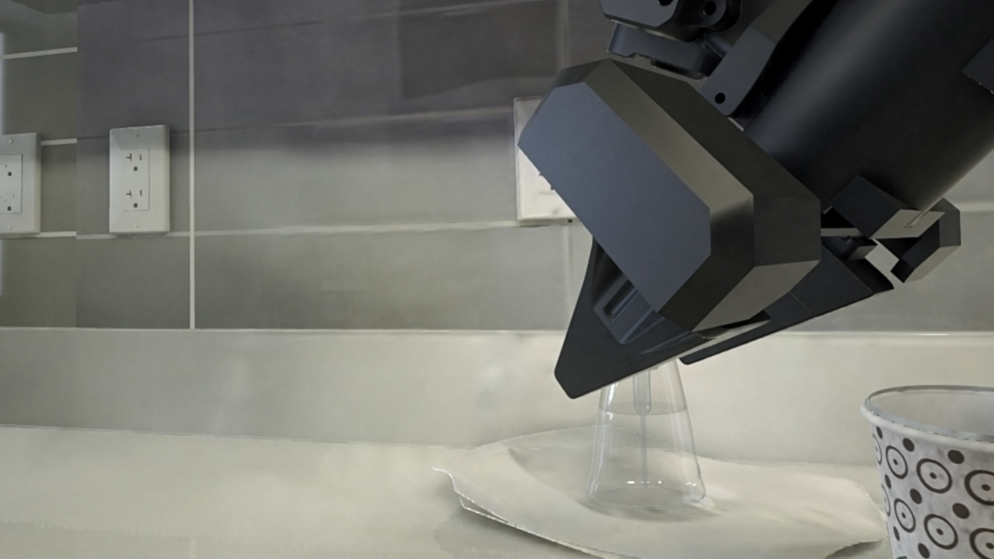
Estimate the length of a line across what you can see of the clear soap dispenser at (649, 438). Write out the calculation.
True span ≈ 6.9 cm
Edge pixels: (593, 451), (691, 430)
Span in pixels = √((691 - 593)² + (451 - 430)²) = 100 px
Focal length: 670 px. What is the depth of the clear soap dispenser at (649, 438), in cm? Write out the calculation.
Depth = focal length · true span / span in pixels = 670 · 6.9 / 100 = 46.2 cm
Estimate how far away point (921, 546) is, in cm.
24.1
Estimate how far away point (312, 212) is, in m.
0.668
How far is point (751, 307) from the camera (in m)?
0.140
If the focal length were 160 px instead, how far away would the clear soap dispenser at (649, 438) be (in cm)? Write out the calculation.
Depth = focal length · true span / span in pixels = 160 · 6.9 / 100 = 11.0 cm
